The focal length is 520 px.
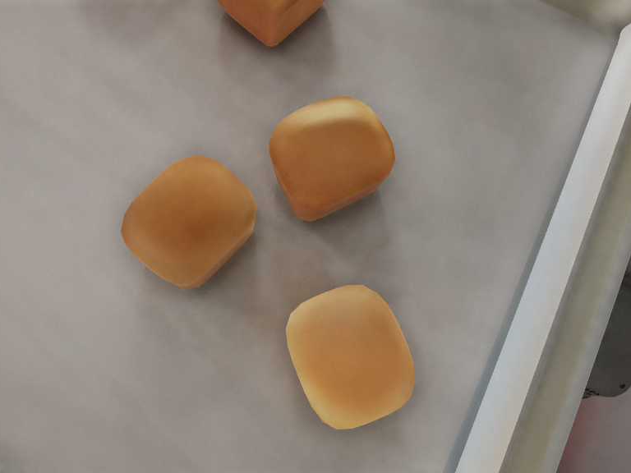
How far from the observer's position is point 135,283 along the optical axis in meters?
0.263

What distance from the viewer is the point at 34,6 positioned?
11.82 inches

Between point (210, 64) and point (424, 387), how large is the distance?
21.1 centimetres

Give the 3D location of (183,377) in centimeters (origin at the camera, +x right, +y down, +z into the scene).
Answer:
(-6.4, 6.8, 25.3)

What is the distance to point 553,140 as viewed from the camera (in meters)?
0.300

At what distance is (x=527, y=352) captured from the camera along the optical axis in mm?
249

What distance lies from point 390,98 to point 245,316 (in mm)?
148

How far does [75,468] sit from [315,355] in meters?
0.127

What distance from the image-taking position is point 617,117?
28.2 cm

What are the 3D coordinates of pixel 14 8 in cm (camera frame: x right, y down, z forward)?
(-17.1, -12.9, 29.9)

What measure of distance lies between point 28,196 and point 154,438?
138 mm

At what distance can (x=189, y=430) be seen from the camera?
247mm

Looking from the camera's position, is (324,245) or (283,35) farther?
(283,35)

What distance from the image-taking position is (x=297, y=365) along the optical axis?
216mm

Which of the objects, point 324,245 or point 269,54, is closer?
point 324,245

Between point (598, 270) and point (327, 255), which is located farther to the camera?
point (327, 255)

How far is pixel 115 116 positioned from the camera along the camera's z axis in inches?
11.26
